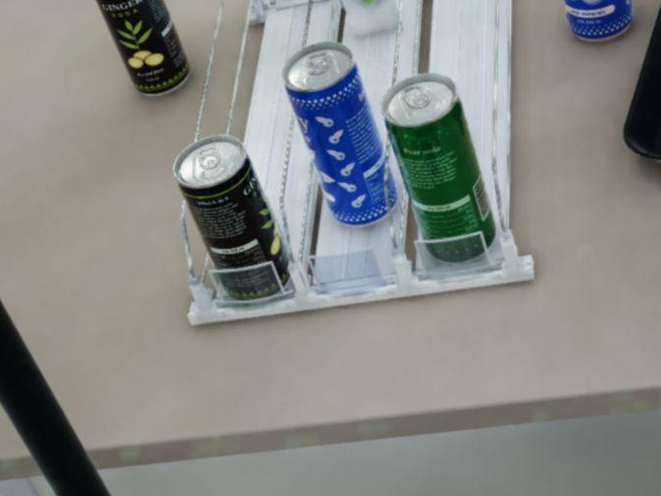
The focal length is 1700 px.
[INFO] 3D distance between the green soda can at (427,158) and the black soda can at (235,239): 0.15 metres
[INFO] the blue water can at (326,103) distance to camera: 1.15 metres
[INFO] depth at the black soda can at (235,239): 1.16 metres
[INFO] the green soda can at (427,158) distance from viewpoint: 1.11 metres
